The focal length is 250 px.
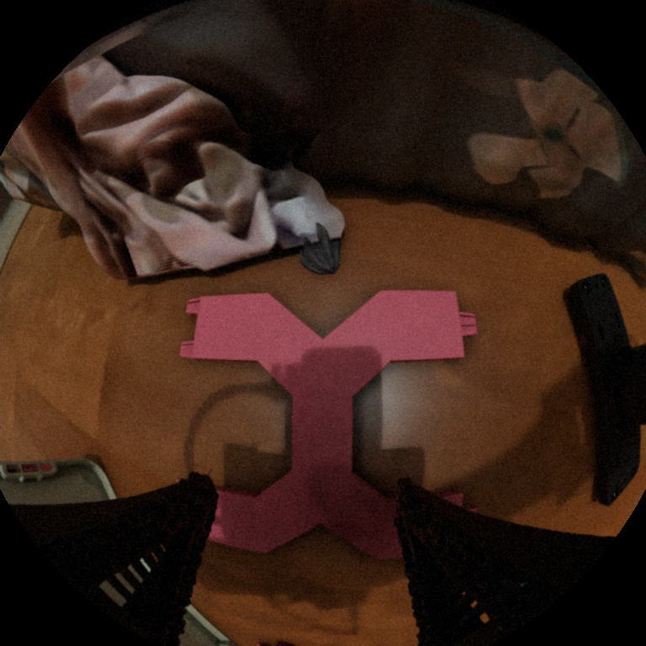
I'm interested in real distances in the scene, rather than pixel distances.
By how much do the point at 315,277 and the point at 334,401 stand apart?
77 millimetres

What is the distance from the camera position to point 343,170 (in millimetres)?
163

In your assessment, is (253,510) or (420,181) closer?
(253,510)

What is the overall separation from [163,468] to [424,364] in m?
0.186

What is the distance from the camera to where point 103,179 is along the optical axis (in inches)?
3.68

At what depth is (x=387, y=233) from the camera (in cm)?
16.3

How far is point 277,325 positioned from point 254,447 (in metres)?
0.073

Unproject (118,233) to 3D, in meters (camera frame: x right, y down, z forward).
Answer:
(-0.144, -0.063, 0.127)

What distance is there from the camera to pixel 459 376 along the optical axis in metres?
0.132

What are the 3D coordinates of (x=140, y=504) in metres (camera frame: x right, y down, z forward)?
(-0.044, 0.044, 0.038)

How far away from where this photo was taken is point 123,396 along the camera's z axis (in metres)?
0.145

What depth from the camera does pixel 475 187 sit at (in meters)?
0.137

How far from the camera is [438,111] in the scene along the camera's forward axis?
0.090m

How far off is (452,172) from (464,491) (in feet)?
0.675

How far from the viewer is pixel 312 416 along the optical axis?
12.5cm

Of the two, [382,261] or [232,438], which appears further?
[382,261]

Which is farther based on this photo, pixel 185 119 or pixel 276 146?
pixel 276 146
